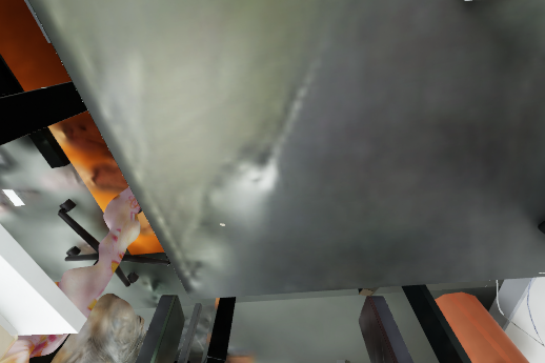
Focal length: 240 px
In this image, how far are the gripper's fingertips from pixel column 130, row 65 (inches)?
5.5
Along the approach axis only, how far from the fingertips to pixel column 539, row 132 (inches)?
2.4
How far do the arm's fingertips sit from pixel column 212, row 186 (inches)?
3.2
